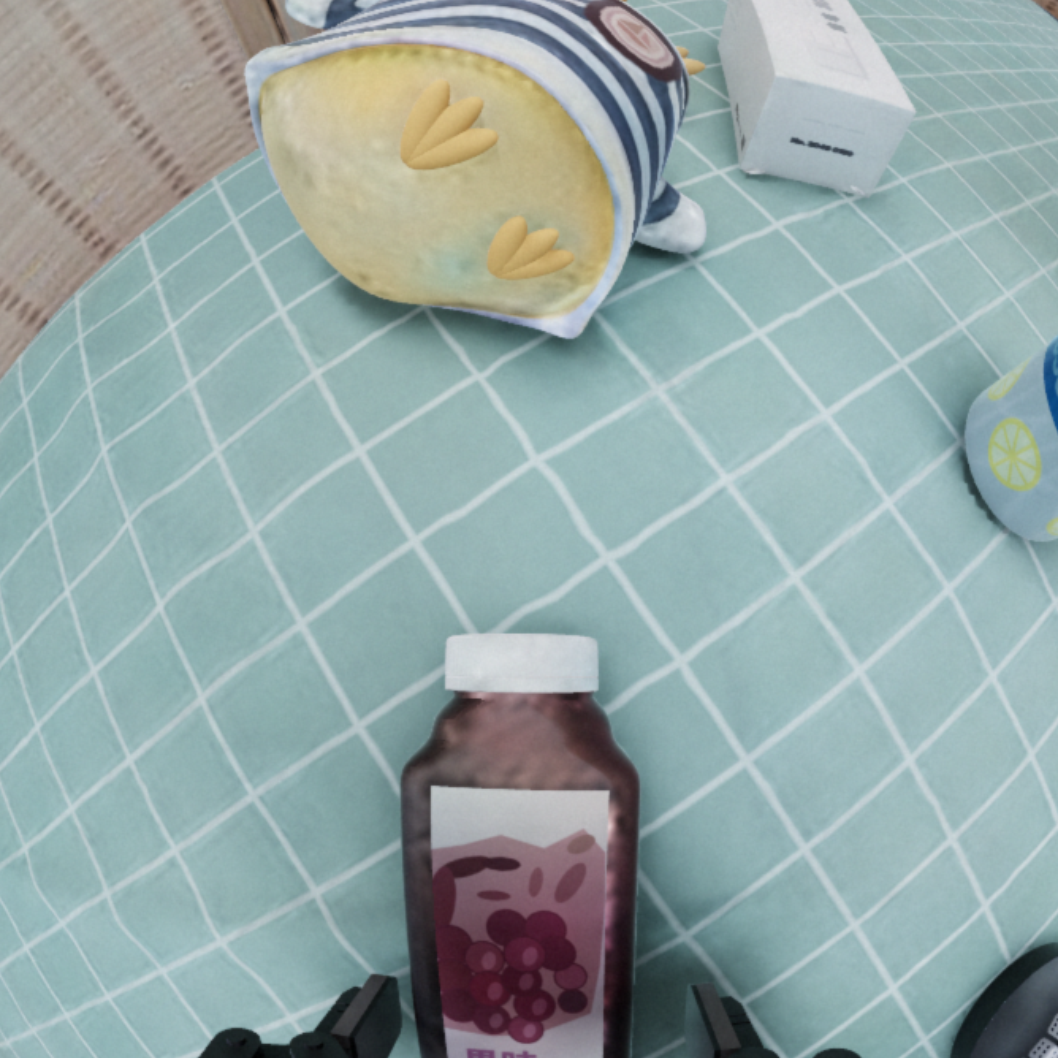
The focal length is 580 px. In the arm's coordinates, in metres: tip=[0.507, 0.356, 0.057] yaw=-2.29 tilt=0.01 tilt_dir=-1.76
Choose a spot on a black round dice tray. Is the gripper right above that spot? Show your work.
Black round dice tray: at (1047, 971)
Going straight down, the gripper lands at: (543, 980)
Offset right in the picture ≈ 0.210 m
Offset up in the picture ≈ -0.037 m
Picture right, in the arm's axes = (cos(yaw), sin(yaw)) = (cos(-2.29), sin(-2.29)) = (-0.659, -0.752)
Picture up, in the arm's axes = (-sin(yaw), cos(yaw)) = (0.752, -0.659)
Move = offset right * picture right + offset up * picture up = 0.210 * (-0.659, -0.752) + (-0.037) * (0.752, -0.659) = (-0.166, -0.134) m
Target = tip + move = (0.507, 0.356) + (-0.166, -0.134) = (0.341, 0.222) m
Distance to move = sqrt((-0.166)^2 + (-0.134)^2) = 0.213 m
Lined up (within 0.02 m)? 0.213 >= 0.02, so no
